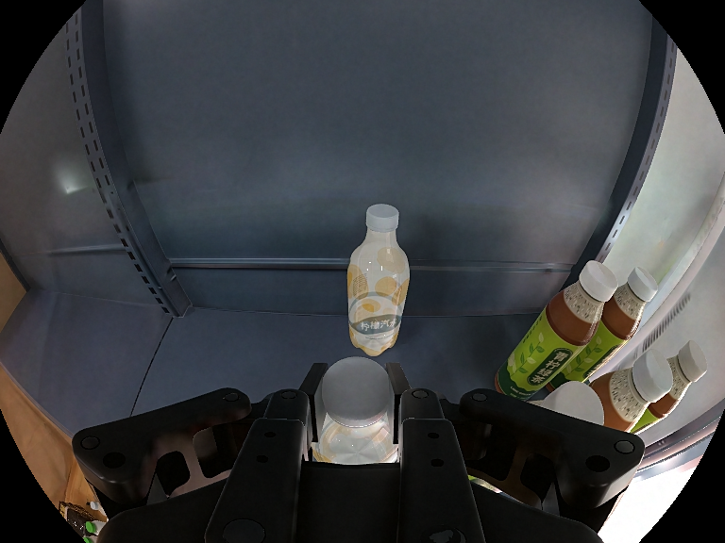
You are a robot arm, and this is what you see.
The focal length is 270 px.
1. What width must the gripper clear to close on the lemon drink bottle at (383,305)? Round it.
Somewhere near 6 centimeters.
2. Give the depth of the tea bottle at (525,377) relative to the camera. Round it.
Looks like 25 centimeters.
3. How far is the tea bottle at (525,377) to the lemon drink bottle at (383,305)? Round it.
Around 19 centimeters.
